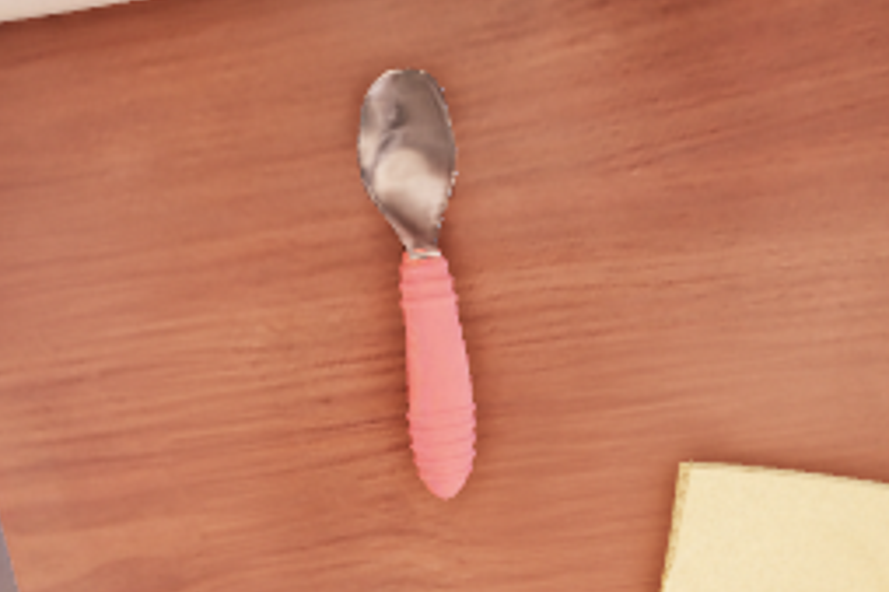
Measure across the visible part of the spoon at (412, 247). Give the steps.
True span: about 13.2 cm
Endpoints: (399, 70), (432, 490)
Apparent span = sqrt((432 - 399)^2 + (490 - 70)^2) = 421 px
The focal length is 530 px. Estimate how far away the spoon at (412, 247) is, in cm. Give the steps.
Distance from the camera = focal length * true span / apparent span = 530 * 13.2 / 421 = 16.6 cm
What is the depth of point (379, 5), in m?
0.169
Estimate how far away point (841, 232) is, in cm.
17.9
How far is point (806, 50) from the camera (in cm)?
17.2
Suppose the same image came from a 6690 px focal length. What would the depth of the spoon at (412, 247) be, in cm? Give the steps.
Distance from the camera = focal length * true span / apparent span = 6690 * 13.2 / 421 = 209.8 cm
